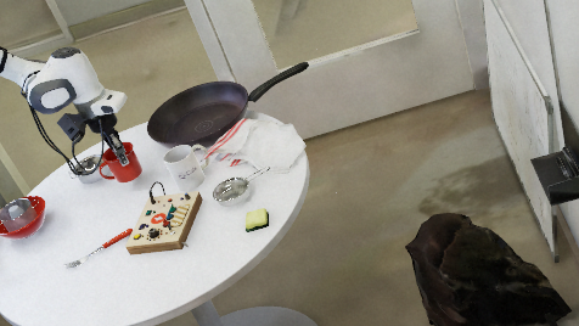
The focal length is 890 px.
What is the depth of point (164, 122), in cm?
267.9
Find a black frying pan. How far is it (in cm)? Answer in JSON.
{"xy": [212, 113], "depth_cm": 267.5}
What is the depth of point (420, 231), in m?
2.587
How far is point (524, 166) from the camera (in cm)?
307.7
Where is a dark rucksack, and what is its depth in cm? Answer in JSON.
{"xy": [498, 280], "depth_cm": 254.2}
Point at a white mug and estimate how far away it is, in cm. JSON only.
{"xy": [186, 178], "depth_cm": 237.6}
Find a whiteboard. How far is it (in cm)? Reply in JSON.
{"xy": [532, 106], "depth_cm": 273.6}
